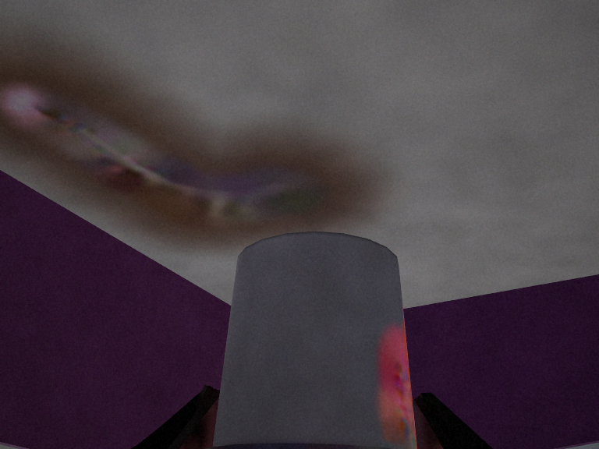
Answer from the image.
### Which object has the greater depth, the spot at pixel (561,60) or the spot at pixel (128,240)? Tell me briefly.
The spot at pixel (128,240) sits farther back.

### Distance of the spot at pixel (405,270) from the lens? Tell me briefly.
Around 21.4 centimetres.

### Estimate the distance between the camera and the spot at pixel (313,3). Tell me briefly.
11.9 centimetres from the camera.

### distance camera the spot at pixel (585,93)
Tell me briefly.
The camera is 13.8 centimetres from the spot at pixel (585,93).

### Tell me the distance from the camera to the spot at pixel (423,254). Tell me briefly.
20.4 centimetres or so.

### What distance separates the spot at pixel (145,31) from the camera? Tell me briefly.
12.7 centimetres from the camera.

